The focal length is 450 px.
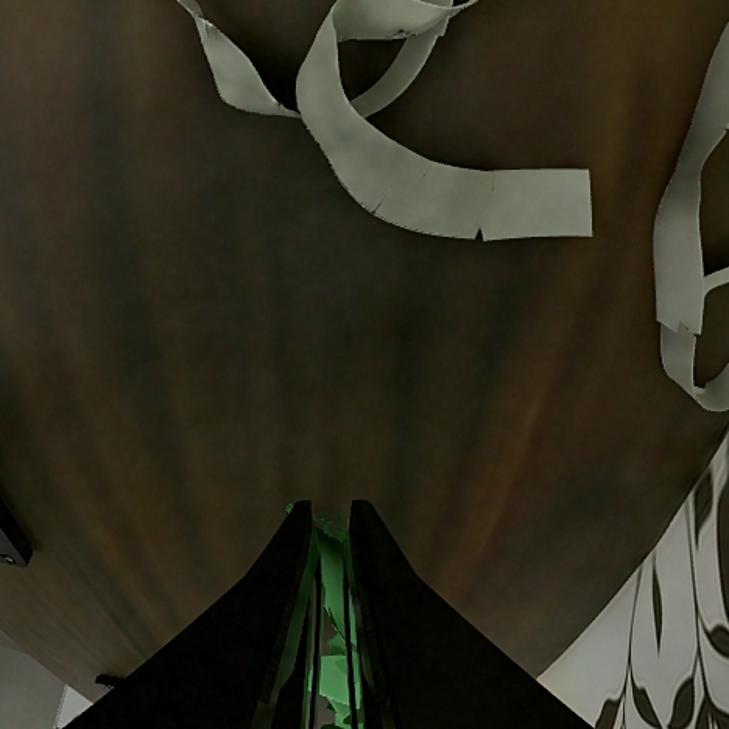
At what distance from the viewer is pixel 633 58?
4.14 inches

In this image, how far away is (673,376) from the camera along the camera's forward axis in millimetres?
161

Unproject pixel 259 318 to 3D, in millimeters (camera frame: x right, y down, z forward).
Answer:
(-35, -16, 148)

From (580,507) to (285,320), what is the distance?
185 mm

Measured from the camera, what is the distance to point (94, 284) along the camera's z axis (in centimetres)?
13.5

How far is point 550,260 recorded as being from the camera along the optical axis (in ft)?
0.470

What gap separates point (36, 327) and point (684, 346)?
254 millimetres

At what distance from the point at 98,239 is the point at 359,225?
0.283ft

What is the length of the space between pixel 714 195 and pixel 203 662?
8.11 inches

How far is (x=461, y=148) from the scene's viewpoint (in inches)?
4.82

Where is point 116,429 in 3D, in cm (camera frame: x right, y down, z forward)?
(-10.6, 2.7, 16.9)

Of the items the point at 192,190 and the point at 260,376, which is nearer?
the point at 192,190

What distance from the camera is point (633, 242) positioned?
0.140 m

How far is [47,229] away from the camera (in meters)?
0.122

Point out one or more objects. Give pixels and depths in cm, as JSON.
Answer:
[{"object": "white ribbon", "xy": [369, 164], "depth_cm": 9.2}]

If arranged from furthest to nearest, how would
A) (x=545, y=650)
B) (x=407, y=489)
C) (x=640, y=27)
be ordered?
(x=545, y=650), (x=407, y=489), (x=640, y=27)

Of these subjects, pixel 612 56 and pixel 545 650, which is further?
pixel 545 650

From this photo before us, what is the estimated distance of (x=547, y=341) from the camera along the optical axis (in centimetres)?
16.0
